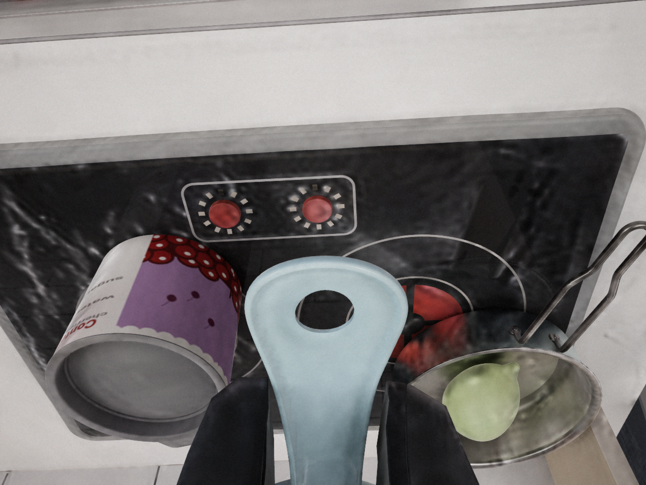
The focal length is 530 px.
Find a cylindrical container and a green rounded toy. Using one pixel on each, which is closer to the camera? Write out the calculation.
Cylindrical container: pixel (188, 298), depth ≈ 19.6 cm
Green rounded toy: pixel (486, 413), depth ≈ 24.6 cm
Comparison: 19.6 < 24.6
Closer: cylindrical container
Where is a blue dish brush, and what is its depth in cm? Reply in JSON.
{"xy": [333, 425], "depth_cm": 11.3}
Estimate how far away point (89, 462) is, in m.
0.34
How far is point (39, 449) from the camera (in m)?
0.33
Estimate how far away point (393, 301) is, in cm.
9.1
